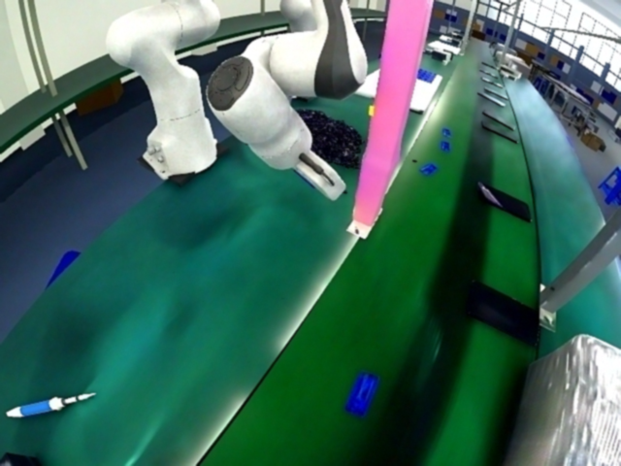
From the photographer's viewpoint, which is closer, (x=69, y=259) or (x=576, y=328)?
(x=576, y=328)

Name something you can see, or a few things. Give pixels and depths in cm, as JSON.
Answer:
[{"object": "black rectangular slab", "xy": [520, 322], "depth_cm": 40.5}, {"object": "pink post", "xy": [388, 124], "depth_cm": 37.8}]

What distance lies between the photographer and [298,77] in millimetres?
318

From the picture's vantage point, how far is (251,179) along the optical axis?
623 mm

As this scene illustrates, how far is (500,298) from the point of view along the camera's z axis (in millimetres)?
440

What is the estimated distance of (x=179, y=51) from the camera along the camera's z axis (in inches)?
64.92

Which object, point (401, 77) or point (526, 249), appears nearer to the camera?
point (401, 77)

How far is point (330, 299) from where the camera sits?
0.44 m

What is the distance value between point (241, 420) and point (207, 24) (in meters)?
0.69

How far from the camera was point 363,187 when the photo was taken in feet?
1.58

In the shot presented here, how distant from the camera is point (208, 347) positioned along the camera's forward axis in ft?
1.22

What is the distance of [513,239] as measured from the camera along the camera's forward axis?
556mm

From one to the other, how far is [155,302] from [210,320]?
10.5 cm

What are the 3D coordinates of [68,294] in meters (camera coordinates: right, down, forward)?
(-0.465, 0.118, 0.391)

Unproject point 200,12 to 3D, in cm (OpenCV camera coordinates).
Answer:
(-21.2, -42.4, 39.5)

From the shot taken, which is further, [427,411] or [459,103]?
[459,103]

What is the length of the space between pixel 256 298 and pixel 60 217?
1.89 m

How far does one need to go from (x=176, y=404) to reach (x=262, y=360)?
0.471 feet
